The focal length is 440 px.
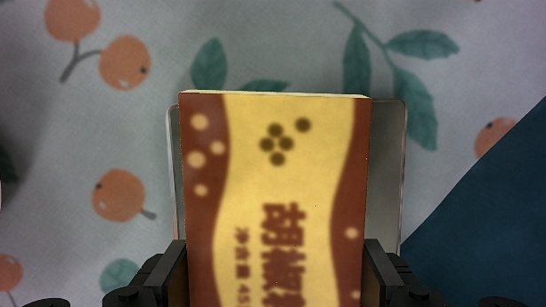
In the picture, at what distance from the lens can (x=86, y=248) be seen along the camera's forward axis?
0.213m

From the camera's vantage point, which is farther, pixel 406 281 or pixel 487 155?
pixel 487 155

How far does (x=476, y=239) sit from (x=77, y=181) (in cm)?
19.5

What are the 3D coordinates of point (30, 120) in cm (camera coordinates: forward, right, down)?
(19.9, -10.9, -1.5)

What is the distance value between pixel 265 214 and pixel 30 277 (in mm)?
147

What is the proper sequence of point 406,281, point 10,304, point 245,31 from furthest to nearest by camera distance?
point 10,304
point 245,31
point 406,281

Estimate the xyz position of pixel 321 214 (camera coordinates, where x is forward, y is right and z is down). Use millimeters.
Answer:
(136, 15, 19)

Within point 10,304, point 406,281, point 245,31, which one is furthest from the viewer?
point 10,304

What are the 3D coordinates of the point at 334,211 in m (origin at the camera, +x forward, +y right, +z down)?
(0.136, 0.019, 0.018)

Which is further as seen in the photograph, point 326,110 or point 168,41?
point 168,41

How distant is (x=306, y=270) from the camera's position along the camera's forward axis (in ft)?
0.458

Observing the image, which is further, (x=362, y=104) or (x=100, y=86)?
(x=100, y=86)

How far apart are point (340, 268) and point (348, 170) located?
3.2cm

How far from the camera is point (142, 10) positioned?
0.189 m

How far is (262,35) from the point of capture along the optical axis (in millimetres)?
192

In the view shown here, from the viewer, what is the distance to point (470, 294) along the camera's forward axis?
221mm

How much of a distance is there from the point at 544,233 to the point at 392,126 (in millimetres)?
104

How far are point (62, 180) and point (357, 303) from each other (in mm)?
145

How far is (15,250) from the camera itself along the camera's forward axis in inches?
8.36

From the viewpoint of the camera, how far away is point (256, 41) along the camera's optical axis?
0.632ft

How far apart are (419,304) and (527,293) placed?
0.158m

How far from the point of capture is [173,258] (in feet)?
0.434

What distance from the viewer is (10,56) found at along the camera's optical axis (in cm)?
19.3
